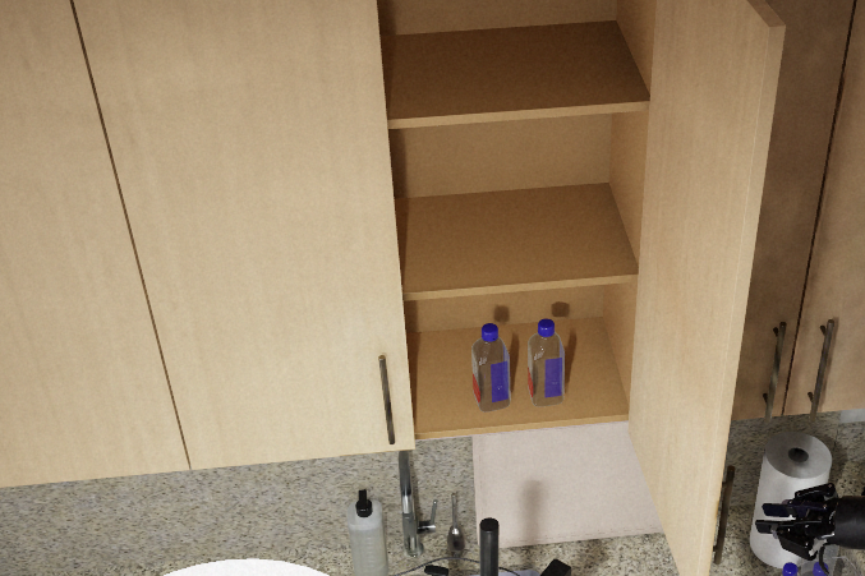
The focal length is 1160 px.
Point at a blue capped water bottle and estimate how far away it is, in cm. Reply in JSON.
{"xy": [495, 377], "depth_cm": 211.7}
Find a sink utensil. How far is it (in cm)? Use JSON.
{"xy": [454, 540], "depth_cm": 262.3}
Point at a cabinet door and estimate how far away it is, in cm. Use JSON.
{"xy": [695, 183], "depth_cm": 155.6}
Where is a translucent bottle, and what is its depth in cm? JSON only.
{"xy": [362, 549], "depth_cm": 255.2}
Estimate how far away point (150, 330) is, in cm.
190.0
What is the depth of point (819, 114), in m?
1.786
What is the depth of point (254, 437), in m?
2.066
